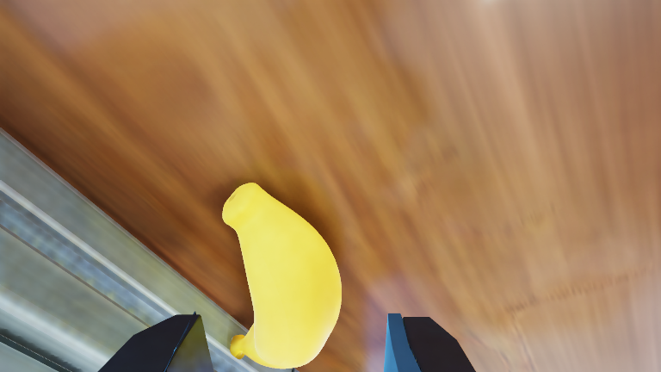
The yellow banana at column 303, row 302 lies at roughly 9.8 cm from the camera.
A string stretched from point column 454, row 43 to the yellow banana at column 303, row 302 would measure 7.7 cm.
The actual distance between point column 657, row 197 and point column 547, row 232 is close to 3.0 cm.
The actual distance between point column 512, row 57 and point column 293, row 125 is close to 5.5 cm.
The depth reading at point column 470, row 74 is 8.4 cm.
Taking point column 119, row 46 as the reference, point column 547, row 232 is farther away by 2.8 cm.
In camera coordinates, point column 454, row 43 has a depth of 8.0 cm.
